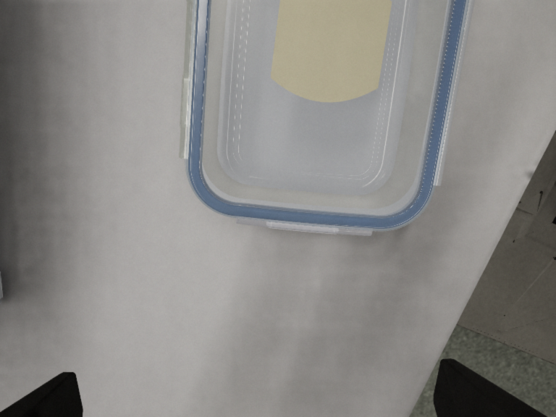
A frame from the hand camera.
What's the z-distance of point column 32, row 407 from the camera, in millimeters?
86
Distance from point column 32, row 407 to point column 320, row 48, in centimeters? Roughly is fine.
13
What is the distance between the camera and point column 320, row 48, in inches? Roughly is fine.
6
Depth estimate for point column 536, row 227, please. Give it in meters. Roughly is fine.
0.60
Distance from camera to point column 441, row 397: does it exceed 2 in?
yes
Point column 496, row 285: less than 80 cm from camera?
yes
